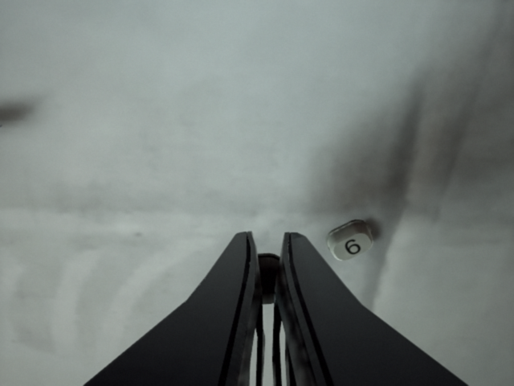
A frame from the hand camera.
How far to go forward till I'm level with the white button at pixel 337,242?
0.018 m along the approach axis.
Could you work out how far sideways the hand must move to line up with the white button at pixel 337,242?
0.018 m right.
